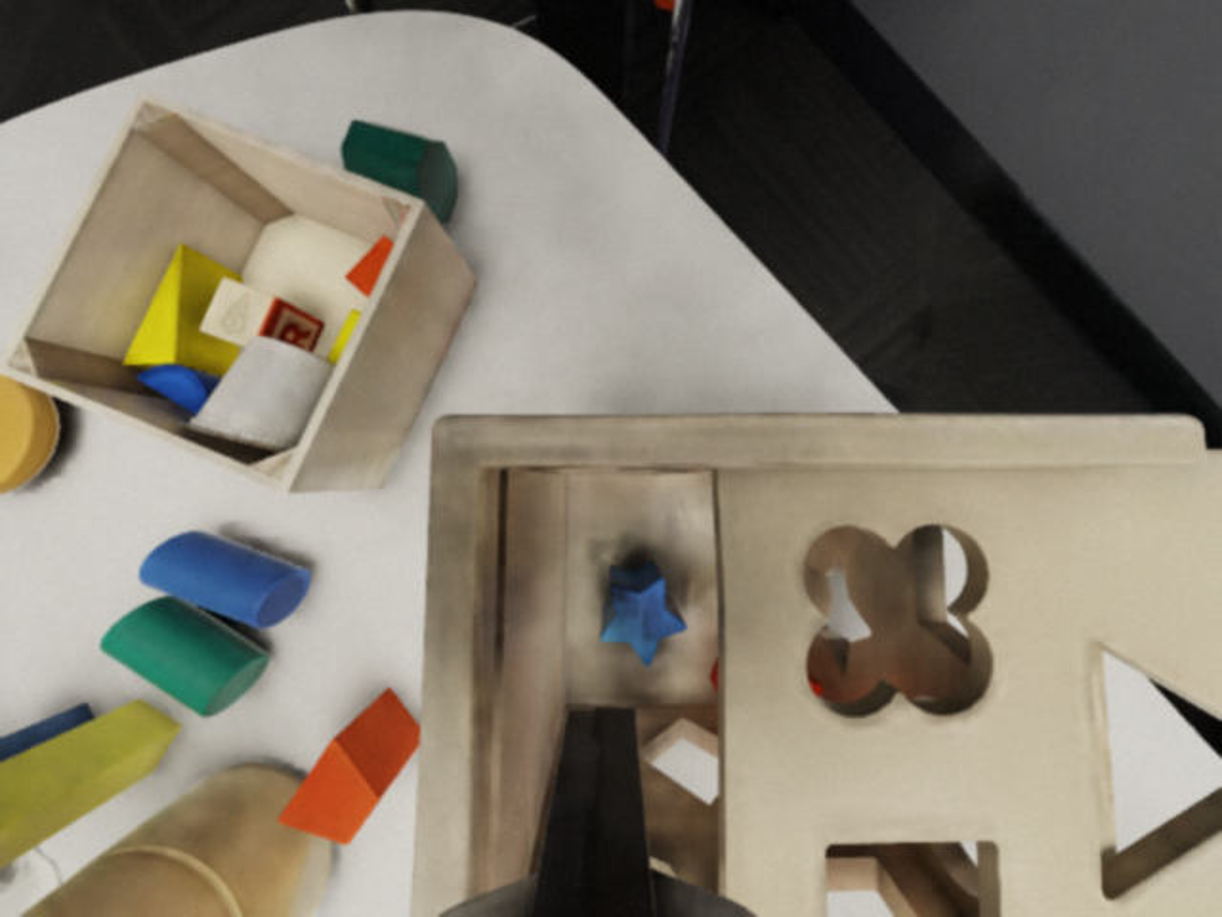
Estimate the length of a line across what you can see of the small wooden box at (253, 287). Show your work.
Real size ≈ 13.1 cm
Endpoints: (185, 450), (309, 155)
Size in the image = √((309 − 185)² + (450 − 155)²) = 320 px
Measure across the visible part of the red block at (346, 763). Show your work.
Real size ≈ 3.3 cm
Endpoints: (325, 748), (386, 792)
Size in the image = √((386 − 325)² + (792 − 748)²) = 75 px
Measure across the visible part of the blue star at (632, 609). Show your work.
Real size ≈ 4.7 cm
Endpoints: (611, 565), (654, 655)
Size in the image = √((654 − 611)² + (655 − 565)²) = 100 px
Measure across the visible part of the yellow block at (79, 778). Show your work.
Real size ≈ 3.9 cm
Endpoints: (53, 737), (97, 806)
Size in the image = √((97 − 53)² + (806 − 737)²) = 82 px
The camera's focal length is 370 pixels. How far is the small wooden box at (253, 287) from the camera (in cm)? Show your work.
Distance = focal length × real size ÷ size in the image = 370 × 13.1 ÷ 320 = 15.1 cm
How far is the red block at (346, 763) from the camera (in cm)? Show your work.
Distance = focal length × real size ÷ size in the image = 370 × 3.3 ÷ 75 = 16.3 cm
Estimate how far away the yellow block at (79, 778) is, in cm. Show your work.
Distance = focal length × real size ÷ size in the image = 370 × 3.9 ÷ 82 = 17.6 cm
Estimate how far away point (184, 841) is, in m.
0.15
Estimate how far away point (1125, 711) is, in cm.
19.9
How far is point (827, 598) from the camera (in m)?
0.17
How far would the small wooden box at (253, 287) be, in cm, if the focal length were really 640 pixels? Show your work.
Distance = focal length × real size ÷ size in the image = 640 × 13.1 ÷ 320 = 26.2 cm
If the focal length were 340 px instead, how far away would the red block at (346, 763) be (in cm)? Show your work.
Distance = focal length × real size ÷ size in the image = 340 × 3.3 ÷ 75 = 15.0 cm
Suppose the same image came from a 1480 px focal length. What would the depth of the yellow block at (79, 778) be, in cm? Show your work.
Distance = focal length × real size ÷ size in the image = 1480 × 3.9 ÷ 82 = 70.4 cm
